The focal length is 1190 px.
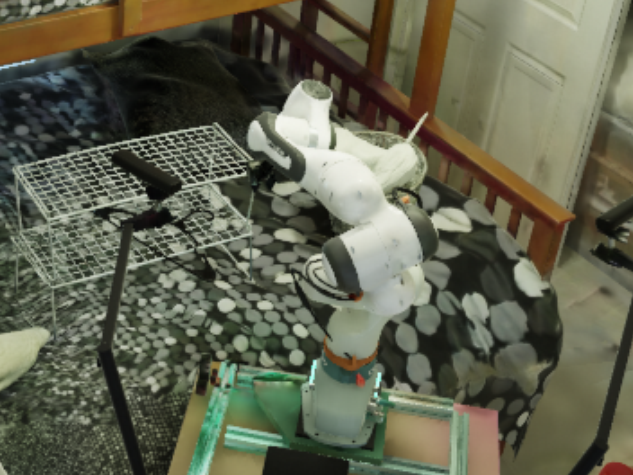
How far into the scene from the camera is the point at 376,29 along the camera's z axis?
373.1cm

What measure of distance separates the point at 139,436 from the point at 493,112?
2.299 metres

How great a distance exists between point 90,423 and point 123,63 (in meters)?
1.435

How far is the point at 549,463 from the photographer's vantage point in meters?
3.805

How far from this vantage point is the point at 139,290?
3.001m

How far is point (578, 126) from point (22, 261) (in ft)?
6.826

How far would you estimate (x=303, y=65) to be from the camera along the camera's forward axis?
415.5cm

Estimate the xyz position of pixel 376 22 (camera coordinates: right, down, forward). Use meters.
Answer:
(0.189, -0.674, 3.717)

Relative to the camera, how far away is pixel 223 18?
4.366 meters

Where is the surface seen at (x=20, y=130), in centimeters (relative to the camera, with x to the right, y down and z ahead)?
(-90.2, -32.5, 355.8)

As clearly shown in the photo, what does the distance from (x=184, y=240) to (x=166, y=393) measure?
1.885 ft

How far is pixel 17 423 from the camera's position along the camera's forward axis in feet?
8.602

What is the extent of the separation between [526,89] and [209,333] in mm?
1926

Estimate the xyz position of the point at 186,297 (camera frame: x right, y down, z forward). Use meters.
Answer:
(-0.329, 0.152, 2.992)

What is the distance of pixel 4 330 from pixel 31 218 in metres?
0.432

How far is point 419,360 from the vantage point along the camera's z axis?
3155 millimetres

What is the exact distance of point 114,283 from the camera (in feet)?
7.621

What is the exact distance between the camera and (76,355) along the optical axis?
9.180ft
